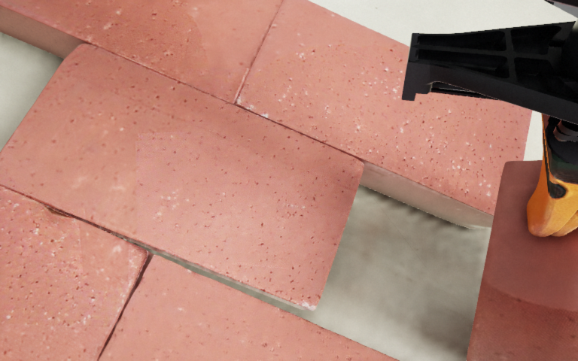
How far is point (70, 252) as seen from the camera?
0.844 ft

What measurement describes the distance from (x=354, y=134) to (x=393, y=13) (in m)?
0.183

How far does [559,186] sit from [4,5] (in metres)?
0.373

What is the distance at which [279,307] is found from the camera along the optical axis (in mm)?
318

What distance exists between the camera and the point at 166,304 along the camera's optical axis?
25.8cm

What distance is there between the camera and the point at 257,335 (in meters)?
0.262

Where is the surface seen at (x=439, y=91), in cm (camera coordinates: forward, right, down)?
(16.5, 6.2, -3.7)

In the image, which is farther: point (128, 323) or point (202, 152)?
point (202, 152)

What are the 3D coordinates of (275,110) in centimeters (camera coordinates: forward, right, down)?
(30.8, -1.0, -5.4)

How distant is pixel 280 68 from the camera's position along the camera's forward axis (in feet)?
1.047

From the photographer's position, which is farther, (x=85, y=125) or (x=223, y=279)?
(x=223, y=279)

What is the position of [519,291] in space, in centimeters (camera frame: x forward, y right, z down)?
(19.9, 11.5, 5.5)

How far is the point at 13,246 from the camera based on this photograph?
0.828ft

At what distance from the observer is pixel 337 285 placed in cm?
33.0

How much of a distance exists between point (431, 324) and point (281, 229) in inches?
6.28

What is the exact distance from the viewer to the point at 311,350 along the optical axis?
26.5cm

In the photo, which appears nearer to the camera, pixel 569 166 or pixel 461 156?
pixel 569 166

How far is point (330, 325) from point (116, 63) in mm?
261

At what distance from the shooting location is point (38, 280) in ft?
0.819

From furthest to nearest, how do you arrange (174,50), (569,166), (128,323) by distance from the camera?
1. (174,50)
2. (128,323)
3. (569,166)

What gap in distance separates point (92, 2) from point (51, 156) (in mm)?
127

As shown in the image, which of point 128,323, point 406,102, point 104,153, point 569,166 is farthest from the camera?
point 406,102

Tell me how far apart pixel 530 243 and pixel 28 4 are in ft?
1.222
